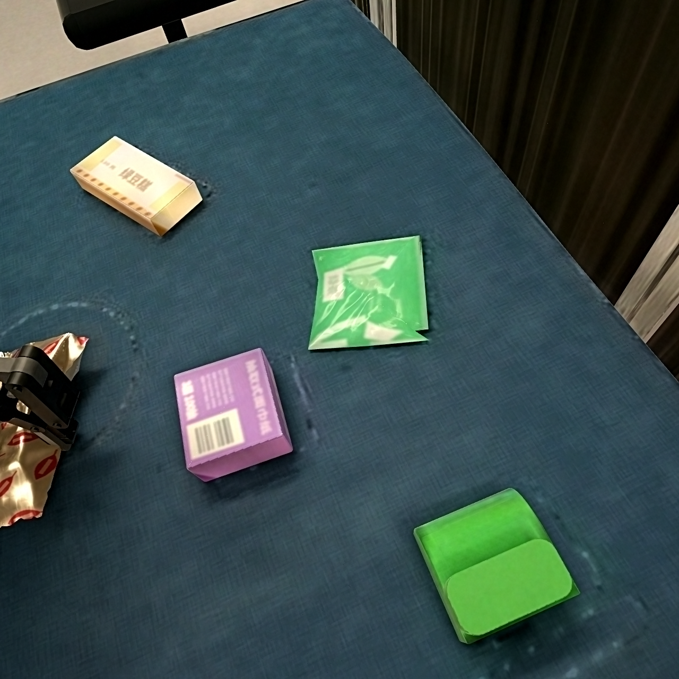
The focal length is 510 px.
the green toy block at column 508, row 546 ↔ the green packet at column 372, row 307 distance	190 mm
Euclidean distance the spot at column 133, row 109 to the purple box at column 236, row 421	411 mm
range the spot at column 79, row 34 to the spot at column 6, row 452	1045 mm
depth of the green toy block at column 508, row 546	273 mm
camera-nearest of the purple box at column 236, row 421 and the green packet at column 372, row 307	the purple box
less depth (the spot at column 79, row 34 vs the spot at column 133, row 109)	the spot at column 133, row 109
